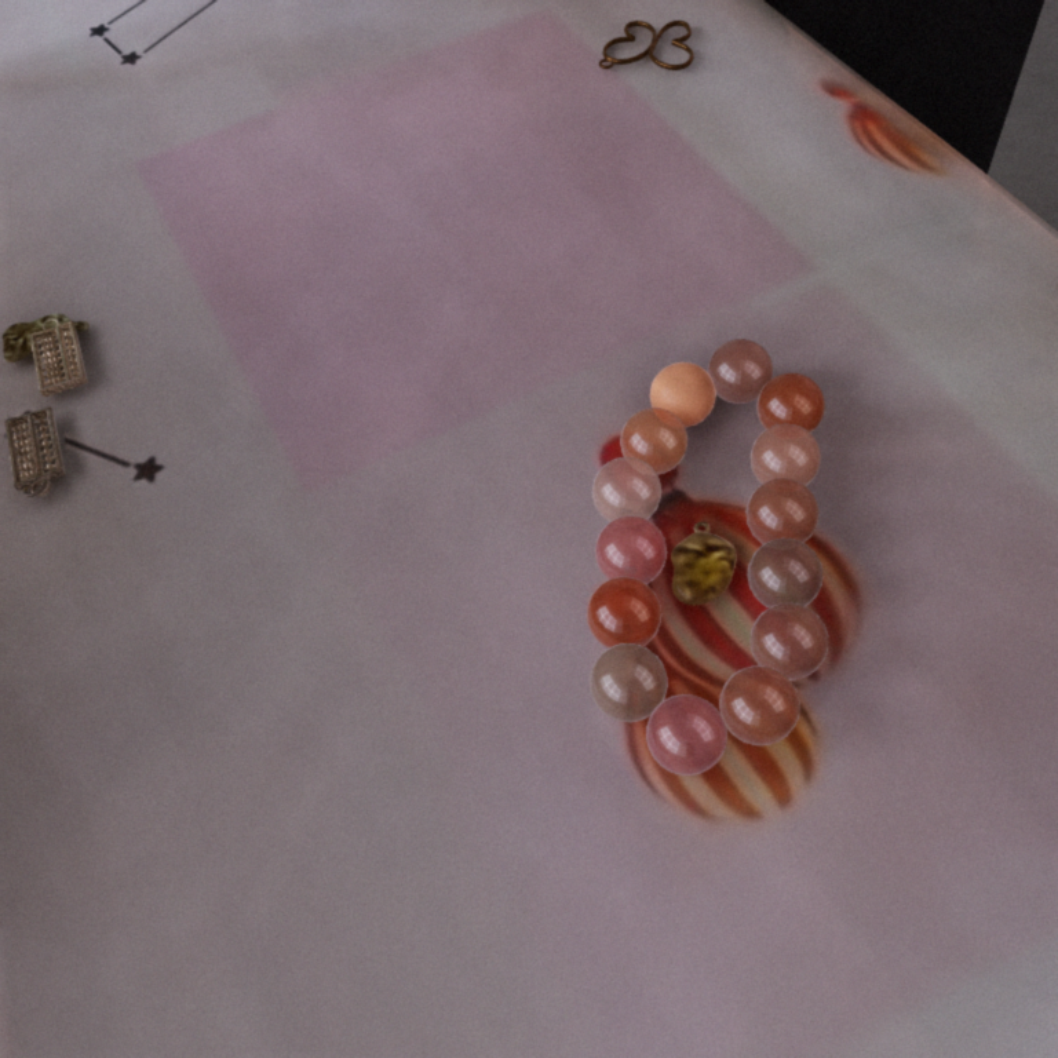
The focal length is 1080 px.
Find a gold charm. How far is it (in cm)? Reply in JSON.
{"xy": [706, 562], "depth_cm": 15.6}
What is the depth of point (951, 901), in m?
0.130
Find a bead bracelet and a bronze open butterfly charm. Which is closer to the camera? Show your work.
Bead bracelet: pixel (776, 577), depth ≈ 14.7 cm
Bronze open butterfly charm: pixel (646, 51), depth ≈ 23.3 cm
Comparison: 14.7 < 23.3
Closer: bead bracelet
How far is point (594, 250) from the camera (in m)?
0.201
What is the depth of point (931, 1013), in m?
0.123
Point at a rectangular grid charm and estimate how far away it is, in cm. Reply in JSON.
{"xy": [62, 386], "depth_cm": 18.9}
